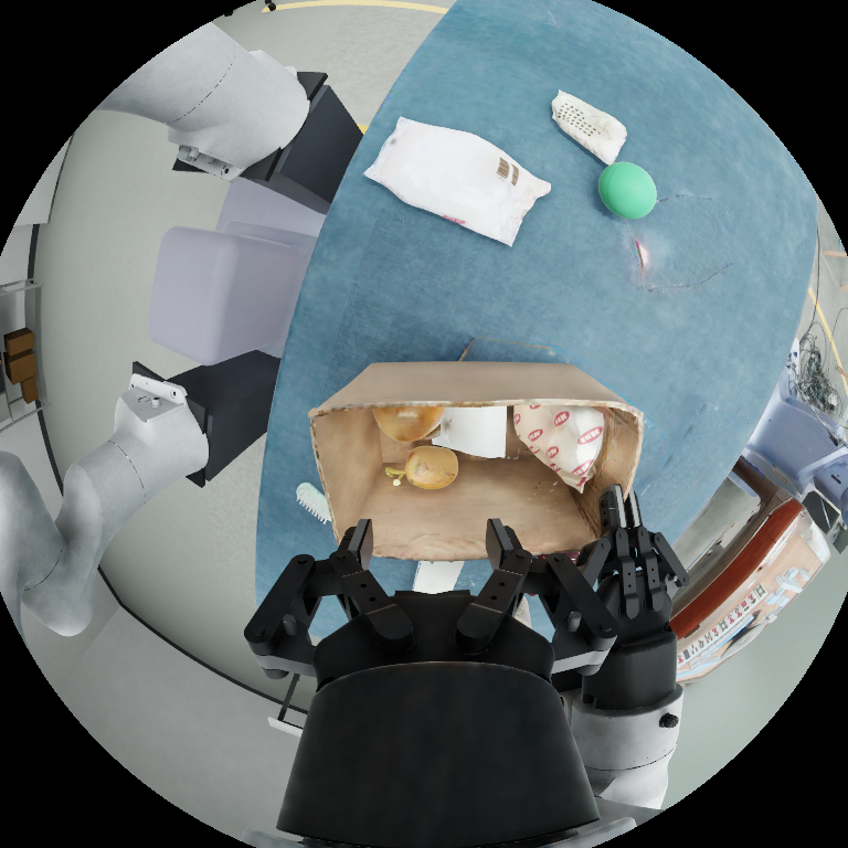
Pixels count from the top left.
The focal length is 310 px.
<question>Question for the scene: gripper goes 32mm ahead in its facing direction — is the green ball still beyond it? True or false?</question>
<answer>True</answer>
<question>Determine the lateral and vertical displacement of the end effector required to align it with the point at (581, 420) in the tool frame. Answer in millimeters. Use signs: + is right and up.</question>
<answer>[122, 58]</answer>
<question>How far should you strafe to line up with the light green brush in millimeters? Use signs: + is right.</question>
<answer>-173</answer>
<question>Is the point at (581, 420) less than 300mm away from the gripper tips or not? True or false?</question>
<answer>True</answer>
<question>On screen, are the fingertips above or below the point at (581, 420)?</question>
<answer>Below</answer>
